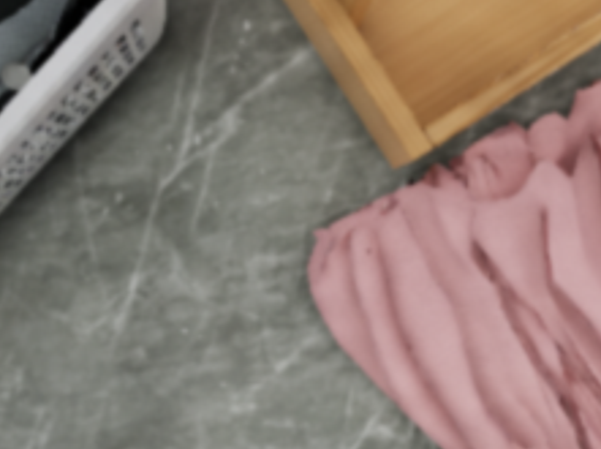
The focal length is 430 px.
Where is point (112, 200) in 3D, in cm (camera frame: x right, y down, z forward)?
(-13.2, -1.8, 28.9)

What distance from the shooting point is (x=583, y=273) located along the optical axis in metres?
0.259

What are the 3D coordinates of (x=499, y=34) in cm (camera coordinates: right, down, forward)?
(12.0, -11.9, 27.2)

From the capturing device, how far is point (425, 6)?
27.2 cm

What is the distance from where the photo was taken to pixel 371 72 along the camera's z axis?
0.231 meters

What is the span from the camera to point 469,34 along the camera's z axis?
0.272 metres

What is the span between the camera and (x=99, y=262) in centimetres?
29.1

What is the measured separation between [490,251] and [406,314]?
0.202ft

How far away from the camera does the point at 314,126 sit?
287 millimetres

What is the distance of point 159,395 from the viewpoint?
0.967 feet

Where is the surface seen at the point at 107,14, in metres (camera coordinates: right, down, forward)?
(-0.087, -0.093, 0.183)

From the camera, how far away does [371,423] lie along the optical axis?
0.966 feet

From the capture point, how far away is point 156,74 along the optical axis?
286mm
